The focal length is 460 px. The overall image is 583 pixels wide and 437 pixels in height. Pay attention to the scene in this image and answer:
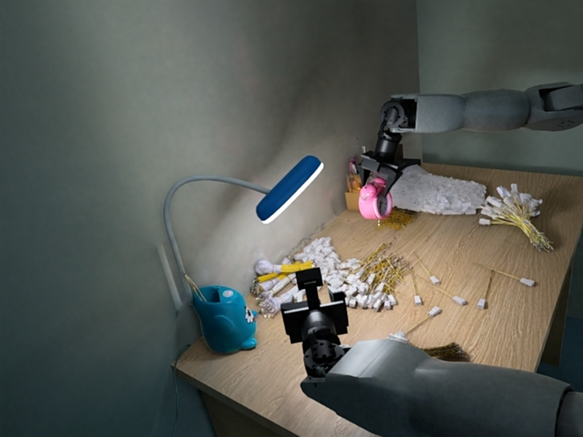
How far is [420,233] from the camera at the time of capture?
51.57 inches

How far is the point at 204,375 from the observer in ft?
3.146

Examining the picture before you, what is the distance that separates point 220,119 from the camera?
3.336 ft

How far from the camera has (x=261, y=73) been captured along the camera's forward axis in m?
1.101

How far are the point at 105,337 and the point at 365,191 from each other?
705 mm

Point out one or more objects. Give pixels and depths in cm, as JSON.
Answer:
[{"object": "desk lamp", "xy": [222, 328], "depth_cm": 97.7}, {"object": "pink alarm clock", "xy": [371, 198], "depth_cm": 119.4}]

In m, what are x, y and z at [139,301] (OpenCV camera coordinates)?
(-0.305, 0.166, 0.913)

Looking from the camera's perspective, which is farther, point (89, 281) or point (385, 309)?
point (385, 309)

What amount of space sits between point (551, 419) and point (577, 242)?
888mm

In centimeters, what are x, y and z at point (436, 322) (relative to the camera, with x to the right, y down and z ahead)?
(31.2, 22.4, 98.2)

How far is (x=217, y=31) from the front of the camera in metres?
0.972

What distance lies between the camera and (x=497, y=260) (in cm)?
113.5

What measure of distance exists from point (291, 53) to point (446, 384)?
0.930 metres

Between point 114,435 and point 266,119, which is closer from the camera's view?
point 114,435

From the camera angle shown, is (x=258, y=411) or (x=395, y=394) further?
(x=258, y=411)

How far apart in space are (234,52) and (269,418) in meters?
0.768

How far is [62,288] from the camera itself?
0.781 meters

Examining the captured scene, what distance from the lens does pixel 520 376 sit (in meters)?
0.475
